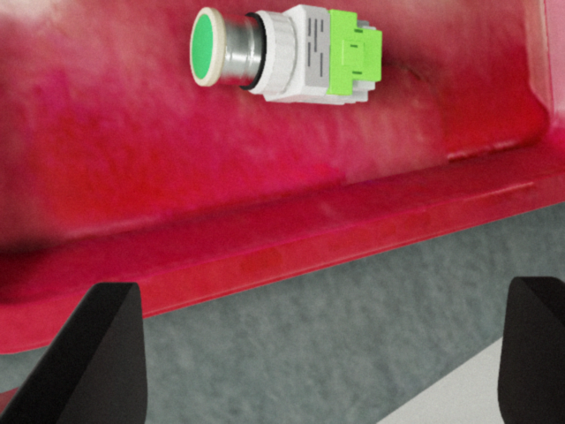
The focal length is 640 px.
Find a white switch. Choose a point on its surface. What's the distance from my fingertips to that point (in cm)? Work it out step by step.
Where the fingertips would meet: at (321, 334), depth ≈ 9.4 cm
White switch: at (335, 74), depth ≈ 21.8 cm
Ahead = object depth - fingertip depth = 21.8 - 9.4 = 12.4 cm
Right of the fingertips ≈ 1.2 cm
Down from the fingertips ≈ -6.5 cm
Total distance = √(ahead² + right² + down²) = √(12.4² + 1.2² + (-6.5)²) = 14.1 cm
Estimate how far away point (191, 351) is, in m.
0.237
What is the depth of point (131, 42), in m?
0.216
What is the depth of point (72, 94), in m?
0.208
